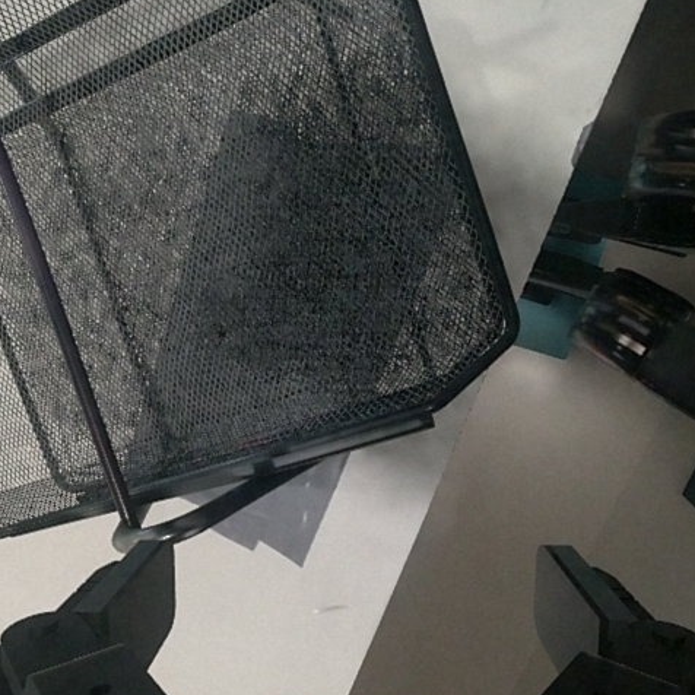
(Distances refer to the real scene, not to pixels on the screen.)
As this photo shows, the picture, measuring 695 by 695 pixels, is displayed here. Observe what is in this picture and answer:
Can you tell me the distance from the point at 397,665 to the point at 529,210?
114.7 cm

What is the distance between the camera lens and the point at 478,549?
1221mm

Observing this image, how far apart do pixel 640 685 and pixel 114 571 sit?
0.314 feet

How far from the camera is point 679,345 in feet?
1.986

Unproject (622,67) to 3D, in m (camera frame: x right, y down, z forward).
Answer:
(0.484, -0.489, 1.097)

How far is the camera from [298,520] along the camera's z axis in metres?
0.506

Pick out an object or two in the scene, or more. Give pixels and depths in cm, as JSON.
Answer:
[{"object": "black mesh file tray", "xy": [124, 497], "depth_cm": 26.2}]

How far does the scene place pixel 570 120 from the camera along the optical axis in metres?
0.436

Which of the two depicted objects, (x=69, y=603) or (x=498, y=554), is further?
(x=498, y=554)

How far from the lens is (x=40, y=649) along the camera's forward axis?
91 mm

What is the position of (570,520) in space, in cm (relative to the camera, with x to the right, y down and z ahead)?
(43.8, 34.1, 117.6)

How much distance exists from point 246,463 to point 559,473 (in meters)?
1.025

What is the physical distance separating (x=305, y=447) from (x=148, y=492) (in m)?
0.085

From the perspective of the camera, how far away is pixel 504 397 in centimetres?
118.6

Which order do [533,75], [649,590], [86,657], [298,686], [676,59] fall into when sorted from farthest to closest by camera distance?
1. [649,590]
2. [676,59]
3. [298,686]
4. [533,75]
5. [86,657]

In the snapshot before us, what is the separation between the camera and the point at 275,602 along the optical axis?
0.518 meters

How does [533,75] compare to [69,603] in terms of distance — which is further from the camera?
[533,75]

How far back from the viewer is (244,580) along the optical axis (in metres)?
0.523
